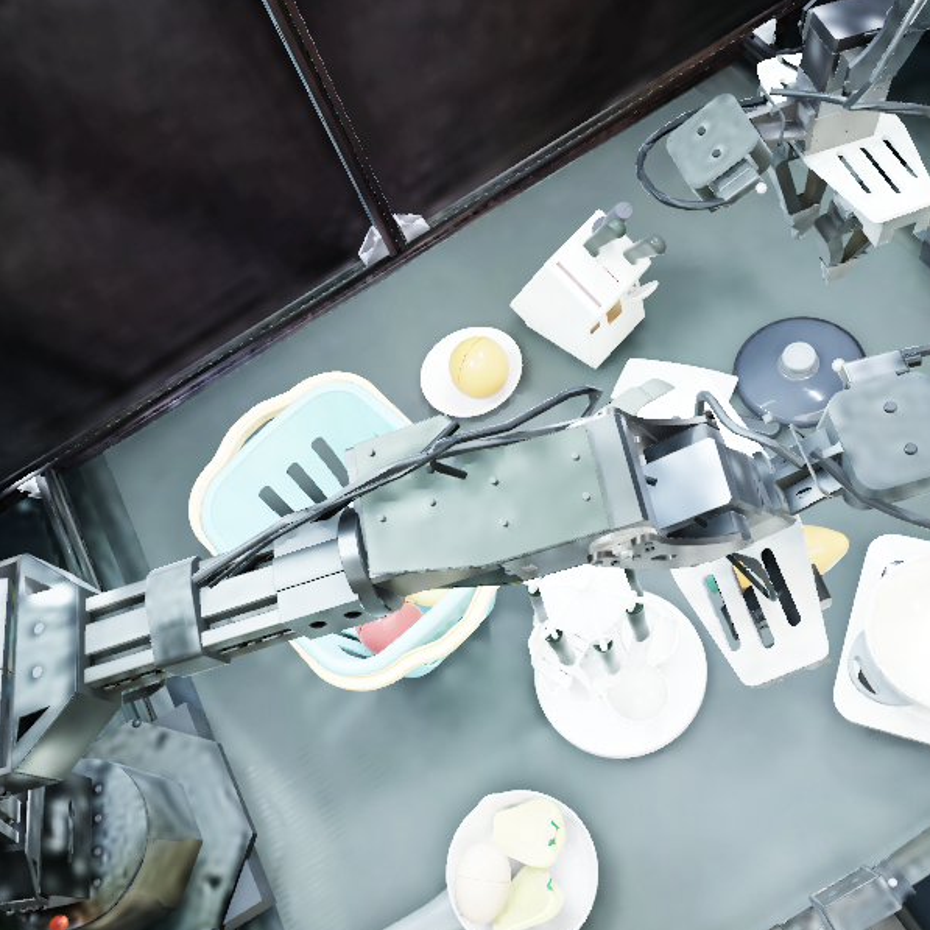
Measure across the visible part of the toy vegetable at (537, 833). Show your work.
True size ≈ 5.7 cm
Edges: (494, 833), (565, 833)
Apparent size = 565 - 494 = 71 px
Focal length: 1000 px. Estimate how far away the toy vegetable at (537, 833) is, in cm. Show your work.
Distance from the camera = focal length × true size / apparent size = 1000 × 5.7 / 71 = 80.3 cm
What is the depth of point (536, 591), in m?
0.671
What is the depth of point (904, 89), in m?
1.006
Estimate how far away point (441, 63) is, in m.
0.918
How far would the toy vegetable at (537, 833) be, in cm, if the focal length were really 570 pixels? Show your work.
Distance from the camera = focal length × true size / apparent size = 570 × 5.7 / 71 = 45.8 cm
